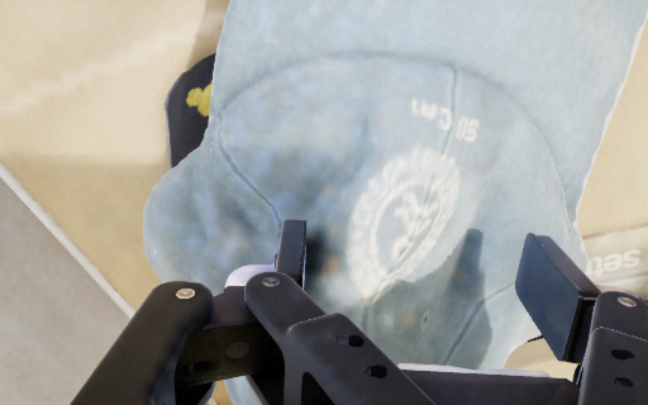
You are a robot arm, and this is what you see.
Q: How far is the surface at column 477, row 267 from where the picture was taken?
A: 0.193 meters
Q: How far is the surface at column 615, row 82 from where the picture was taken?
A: 0.196 meters
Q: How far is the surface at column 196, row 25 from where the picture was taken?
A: 0.235 meters
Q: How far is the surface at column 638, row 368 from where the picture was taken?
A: 0.089 meters
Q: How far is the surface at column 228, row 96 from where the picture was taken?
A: 0.194 meters
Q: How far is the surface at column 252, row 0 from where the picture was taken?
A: 0.182 meters
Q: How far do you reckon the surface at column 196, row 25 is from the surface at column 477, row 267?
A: 0.162 meters
